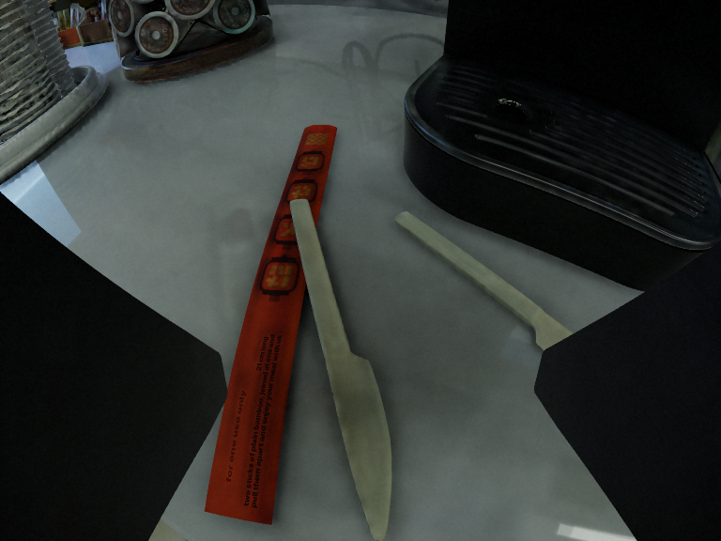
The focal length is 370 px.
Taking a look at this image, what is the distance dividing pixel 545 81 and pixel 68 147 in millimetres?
394

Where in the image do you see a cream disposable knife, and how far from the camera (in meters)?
(375, 465), 0.111 meters

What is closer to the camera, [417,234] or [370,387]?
[370,387]

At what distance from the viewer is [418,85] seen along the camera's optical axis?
19.5cm

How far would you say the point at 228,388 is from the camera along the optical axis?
0.416ft

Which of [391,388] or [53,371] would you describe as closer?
[53,371]

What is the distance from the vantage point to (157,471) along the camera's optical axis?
0.156 ft

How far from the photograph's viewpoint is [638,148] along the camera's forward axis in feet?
0.543

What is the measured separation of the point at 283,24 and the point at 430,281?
45.1 cm

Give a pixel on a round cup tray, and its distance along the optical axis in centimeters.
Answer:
(53, 125), 24.9 centimeters

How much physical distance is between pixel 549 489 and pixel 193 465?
126 mm

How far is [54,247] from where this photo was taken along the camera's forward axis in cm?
3.1

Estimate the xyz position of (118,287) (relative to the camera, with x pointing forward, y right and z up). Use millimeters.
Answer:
(43, -32, -2)

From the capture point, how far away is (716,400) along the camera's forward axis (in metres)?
0.029

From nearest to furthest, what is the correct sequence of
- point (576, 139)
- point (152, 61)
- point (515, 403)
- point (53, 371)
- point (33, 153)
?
point (53, 371) → point (515, 403) → point (576, 139) → point (33, 153) → point (152, 61)

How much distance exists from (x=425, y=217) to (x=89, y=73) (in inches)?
15.44

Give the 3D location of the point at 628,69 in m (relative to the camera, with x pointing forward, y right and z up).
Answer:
(0.170, 0.169, 0.127)

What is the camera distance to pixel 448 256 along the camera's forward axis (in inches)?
6.42

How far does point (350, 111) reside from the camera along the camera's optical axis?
254mm

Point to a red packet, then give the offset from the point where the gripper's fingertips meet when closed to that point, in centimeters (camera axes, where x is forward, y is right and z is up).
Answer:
(253,461), offset (3.0, -4.1, -4.0)
